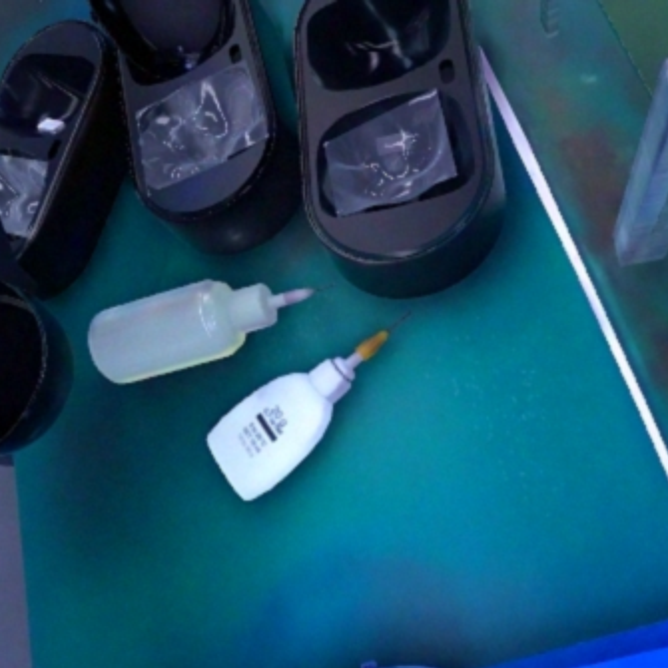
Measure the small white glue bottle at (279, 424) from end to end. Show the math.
Actual span ~ 6.1 cm
Edge pixels: (223, 473), (317, 392)
Apparent span = sqrt((317 - 223)**2 + (473 - 392)**2) = 124 px
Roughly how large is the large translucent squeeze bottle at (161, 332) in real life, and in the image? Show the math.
Actual span ~ 7.5 cm
Edge pixels: (92, 352), (228, 314)
Apparent span = sqrt((228 - 92)**2 + (352 - 314)**2) = 141 px
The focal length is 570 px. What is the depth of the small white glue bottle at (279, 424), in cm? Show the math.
Distance = focal length * actual span / apparent span = 570 * 6.1 / 124 = 28.0 cm
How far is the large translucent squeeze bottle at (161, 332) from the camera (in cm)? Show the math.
Distance = focal length * actual span / apparent span = 570 * 7.5 / 141 = 30.3 cm
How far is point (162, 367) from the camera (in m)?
0.295
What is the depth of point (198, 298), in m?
0.278
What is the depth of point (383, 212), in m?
0.254
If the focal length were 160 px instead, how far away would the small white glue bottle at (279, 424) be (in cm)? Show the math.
Distance = focal length * actual span / apparent span = 160 * 6.1 / 124 = 7.9 cm
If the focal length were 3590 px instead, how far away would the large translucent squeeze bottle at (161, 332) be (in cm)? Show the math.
Distance = focal length * actual span / apparent span = 3590 * 7.5 / 141 = 191.0 cm
